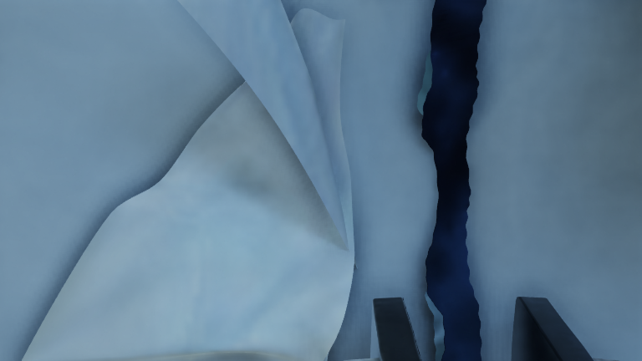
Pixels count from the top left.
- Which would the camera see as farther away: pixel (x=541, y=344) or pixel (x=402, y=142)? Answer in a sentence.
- Of the pair pixel (x=541, y=344) and pixel (x=402, y=142), the one farther out is pixel (x=402, y=142).
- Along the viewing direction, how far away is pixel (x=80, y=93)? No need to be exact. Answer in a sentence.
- The distance from the camera to pixel (x=80, y=93) is 18 centimetres.
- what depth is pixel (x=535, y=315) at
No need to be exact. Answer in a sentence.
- The distance from the camera to pixel (x=535, y=315) is 15 centimetres.
